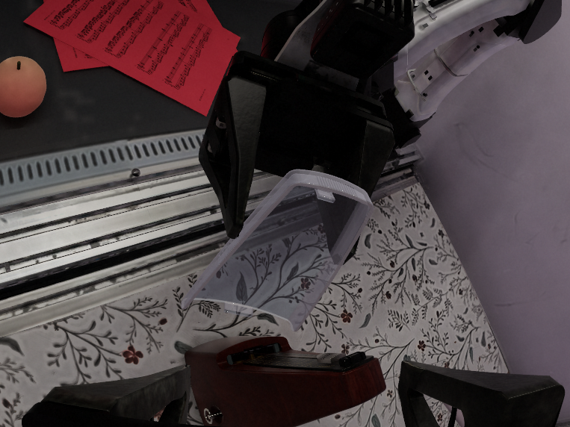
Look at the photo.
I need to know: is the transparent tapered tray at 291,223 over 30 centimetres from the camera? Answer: no
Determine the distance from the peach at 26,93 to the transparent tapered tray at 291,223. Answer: 32.6 centimetres
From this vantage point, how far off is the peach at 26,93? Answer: 32.6 centimetres
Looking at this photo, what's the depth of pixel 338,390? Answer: 23.4 centimetres
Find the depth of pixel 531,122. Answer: 61.6 centimetres
